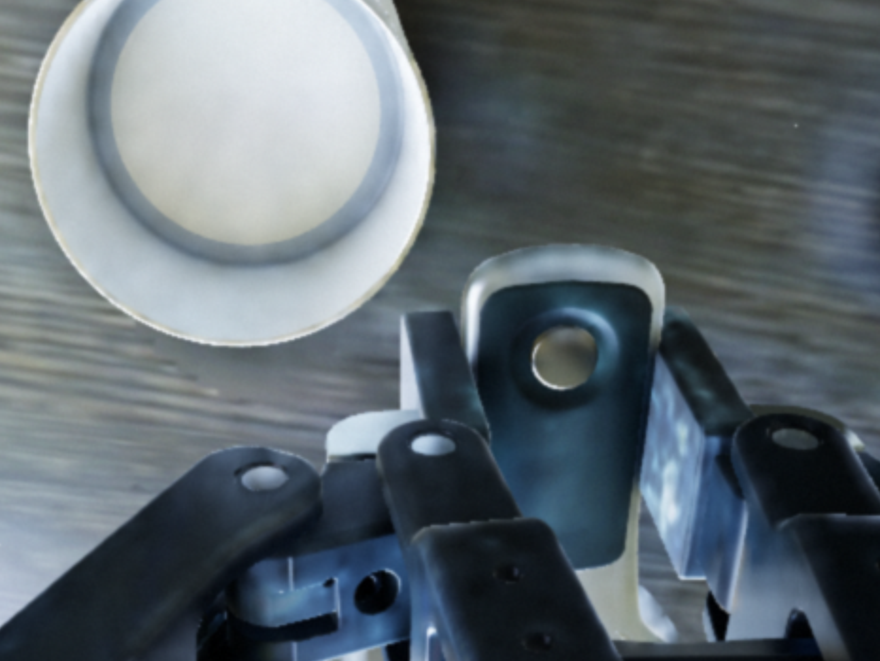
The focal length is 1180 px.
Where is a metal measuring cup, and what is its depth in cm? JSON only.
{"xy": [172, 182], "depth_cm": 24.6}
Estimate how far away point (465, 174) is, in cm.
24.5
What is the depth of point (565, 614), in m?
0.09
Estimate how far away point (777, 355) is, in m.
0.26
